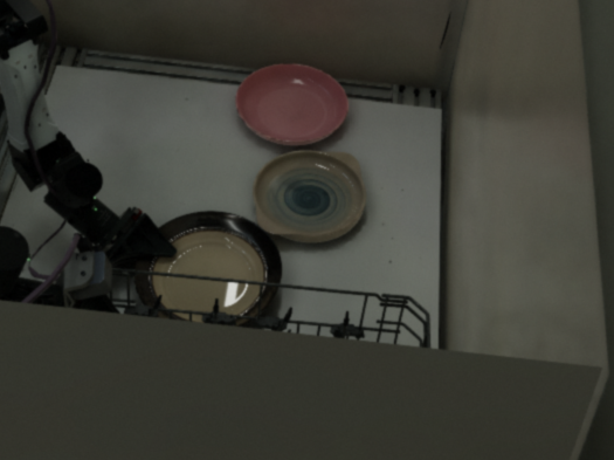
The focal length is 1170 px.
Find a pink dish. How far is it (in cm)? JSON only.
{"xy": [318, 101], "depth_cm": 211.8}
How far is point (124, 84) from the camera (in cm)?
211.6
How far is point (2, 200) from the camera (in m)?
1.915
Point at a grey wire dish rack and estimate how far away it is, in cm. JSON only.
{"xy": [342, 330], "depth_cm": 167.8}
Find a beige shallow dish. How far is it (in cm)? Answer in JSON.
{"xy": [331, 192], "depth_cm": 195.6}
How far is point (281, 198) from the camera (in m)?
1.938
